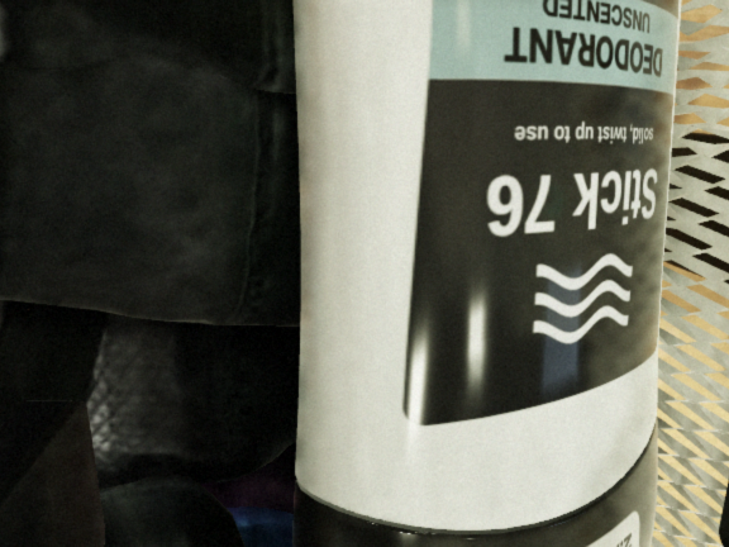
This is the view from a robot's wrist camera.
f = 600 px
Query: how far away is the white container at pixel (506,361) from the camera in this shot
[m]
Result: Close to 0.067 m.
Query: how far away is the surface at (623,288) from the camera in this shot
[m]
Result: Close to 0.076 m.
Query: how far away is the surface at (153,407) from the camera in this shot
[m]
Result: Close to 0.101 m.
